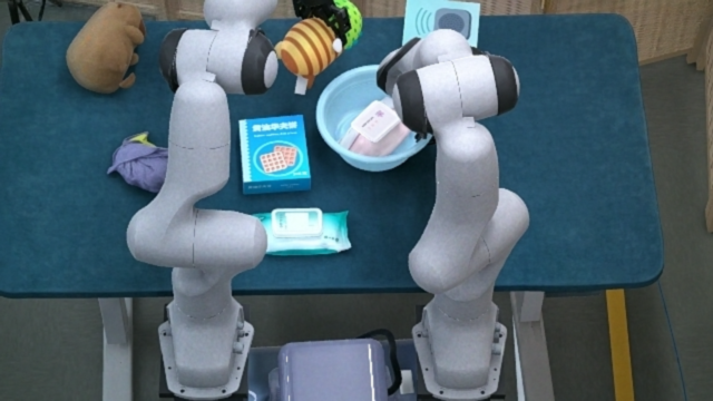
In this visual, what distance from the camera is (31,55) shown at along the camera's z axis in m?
4.148

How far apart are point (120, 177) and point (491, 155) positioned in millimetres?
1016

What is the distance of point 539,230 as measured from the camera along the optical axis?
153.67 inches

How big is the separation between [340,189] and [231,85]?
62.8 cm

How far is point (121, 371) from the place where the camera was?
14.844 feet

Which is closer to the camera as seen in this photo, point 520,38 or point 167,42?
point 167,42

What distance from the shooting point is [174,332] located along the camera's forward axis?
364.5 cm

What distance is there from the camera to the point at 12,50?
4.154 meters

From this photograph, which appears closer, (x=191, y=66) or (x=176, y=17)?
(x=191, y=66)

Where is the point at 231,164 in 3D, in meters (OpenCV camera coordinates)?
(-0.264, -0.076, 3.988)

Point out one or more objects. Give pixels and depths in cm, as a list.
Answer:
- blue waffle box [266,166]: 393.0 cm
- brown capybara plush [99,52]: 402.3 cm
- wet wipes pack [293,226]: 383.5 cm

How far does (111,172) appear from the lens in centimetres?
397.3

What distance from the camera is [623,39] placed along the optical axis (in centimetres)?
419.3

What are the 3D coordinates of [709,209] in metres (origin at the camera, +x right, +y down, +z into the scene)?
(0.891, 0.024, 4.788)

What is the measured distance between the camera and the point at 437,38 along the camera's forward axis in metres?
3.322

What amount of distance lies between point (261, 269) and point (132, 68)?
0.594 metres

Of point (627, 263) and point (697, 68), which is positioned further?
point (697, 68)

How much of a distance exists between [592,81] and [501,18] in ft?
0.851
